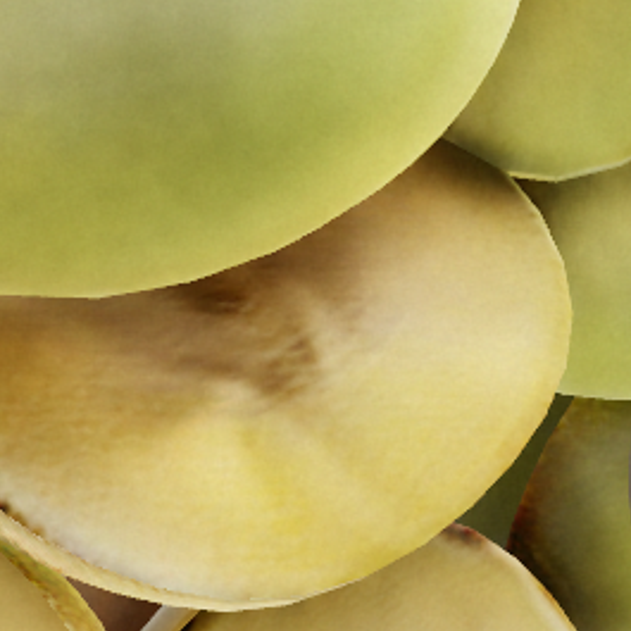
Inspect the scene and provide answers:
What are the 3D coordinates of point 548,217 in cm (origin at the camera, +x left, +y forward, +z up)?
(-2.2, 17.5, 0.9)

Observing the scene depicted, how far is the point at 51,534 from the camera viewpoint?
0.143m

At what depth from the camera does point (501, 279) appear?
6.37 inches

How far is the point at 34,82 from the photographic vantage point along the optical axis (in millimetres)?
114

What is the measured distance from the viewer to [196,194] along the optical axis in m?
0.124

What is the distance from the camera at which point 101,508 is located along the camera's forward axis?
144mm

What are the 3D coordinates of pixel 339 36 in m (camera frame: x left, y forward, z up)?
(-0.002, 0.119, 0.018)

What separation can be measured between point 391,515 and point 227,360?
19 mm

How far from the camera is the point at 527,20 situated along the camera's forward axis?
15.4 cm

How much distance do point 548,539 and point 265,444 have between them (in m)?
0.065

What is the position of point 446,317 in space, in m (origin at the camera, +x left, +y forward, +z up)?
(-0.011, 0.159, 0.000)

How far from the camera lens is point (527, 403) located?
154 millimetres

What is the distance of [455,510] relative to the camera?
14.8 centimetres

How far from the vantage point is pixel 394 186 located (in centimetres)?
16.7
